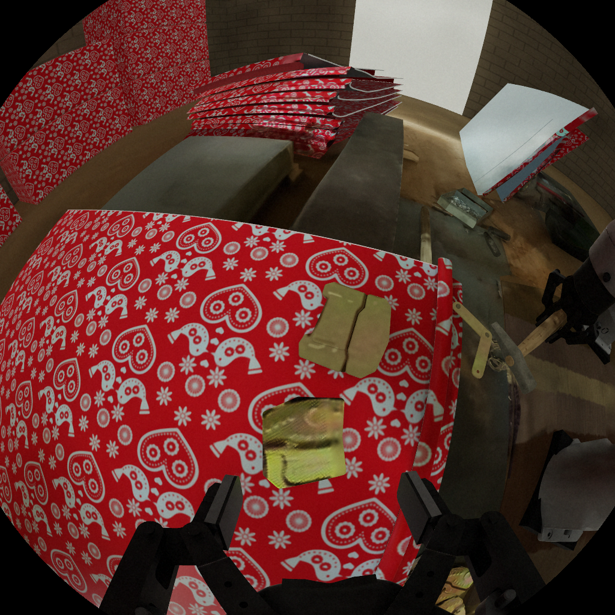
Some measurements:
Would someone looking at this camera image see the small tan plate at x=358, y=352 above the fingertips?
yes
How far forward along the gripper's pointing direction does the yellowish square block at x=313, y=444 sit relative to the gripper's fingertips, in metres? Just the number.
0.048
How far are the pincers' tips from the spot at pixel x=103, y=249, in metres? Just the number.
0.405
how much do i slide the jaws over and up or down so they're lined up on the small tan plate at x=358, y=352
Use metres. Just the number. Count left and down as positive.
-0.035, -0.053
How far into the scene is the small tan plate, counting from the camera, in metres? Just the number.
0.205
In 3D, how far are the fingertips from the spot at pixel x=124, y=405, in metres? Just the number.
0.195
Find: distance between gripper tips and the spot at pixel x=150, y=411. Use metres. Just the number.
0.164
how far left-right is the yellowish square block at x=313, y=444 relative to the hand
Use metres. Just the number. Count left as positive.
0.003
